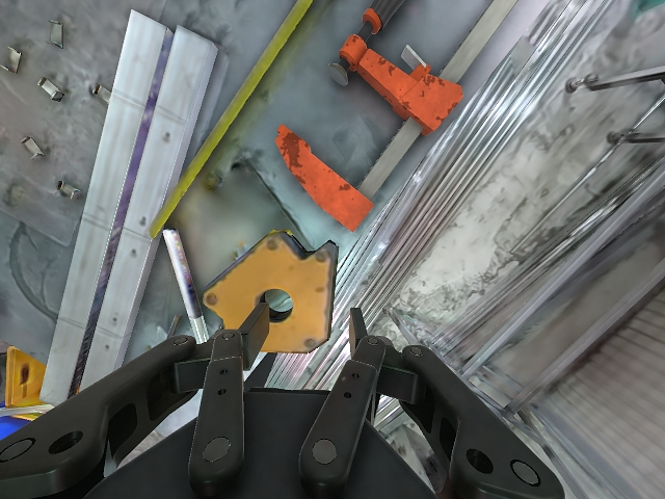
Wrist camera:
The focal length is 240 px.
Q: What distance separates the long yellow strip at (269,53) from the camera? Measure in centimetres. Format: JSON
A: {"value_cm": 17.0}
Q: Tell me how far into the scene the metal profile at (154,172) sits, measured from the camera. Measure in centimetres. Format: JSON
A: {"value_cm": 18.5}
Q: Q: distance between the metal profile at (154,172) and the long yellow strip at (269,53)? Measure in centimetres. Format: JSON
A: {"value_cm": 12.5}
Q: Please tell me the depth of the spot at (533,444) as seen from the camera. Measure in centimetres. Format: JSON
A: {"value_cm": 112.6}
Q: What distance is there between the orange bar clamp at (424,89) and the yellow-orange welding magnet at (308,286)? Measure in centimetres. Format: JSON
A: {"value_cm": 16.6}
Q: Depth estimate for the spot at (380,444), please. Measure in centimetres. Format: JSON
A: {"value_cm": 6.6}
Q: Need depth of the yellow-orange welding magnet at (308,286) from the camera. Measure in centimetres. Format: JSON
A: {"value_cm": 19.4}
